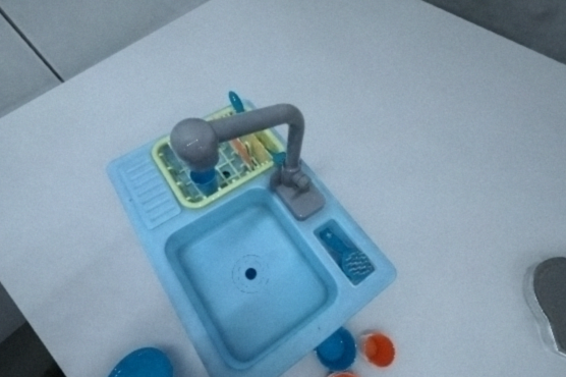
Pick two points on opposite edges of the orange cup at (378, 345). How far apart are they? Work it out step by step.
Actual size: about 4.2 cm
Edges: (367, 360), (386, 336)
Size in the image = sqrt((386 - 367)^2 + (360 - 336)^2) = 31 px
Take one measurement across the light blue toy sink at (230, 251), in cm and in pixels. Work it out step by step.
Actual size: about 26.5 cm
Edges: (163, 290), (331, 193)
Size in the image = sqrt((331 - 163)^2 + (290 - 193)^2) = 194 px
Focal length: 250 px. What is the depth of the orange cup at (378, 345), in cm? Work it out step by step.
Depth = focal length * actual size / size in the image = 250 * 4.2 / 31 = 33.9 cm
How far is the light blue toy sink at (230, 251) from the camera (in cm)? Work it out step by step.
Depth = focal length * actual size / size in the image = 250 * 26.5 / 194 = 34.1 cm
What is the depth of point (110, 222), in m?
0.452
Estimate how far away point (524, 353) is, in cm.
37.9
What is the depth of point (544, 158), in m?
0.523
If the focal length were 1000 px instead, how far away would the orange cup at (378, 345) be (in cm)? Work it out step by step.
Depth = focal length * actual size / size in the image = 1000 * 4.2 / 31 = 135.5 cm
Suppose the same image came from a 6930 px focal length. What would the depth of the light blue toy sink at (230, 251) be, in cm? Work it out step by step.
Depth = focal length * actual size / size in the image = 6930 * 26.5 / 194 = 946.6 cm
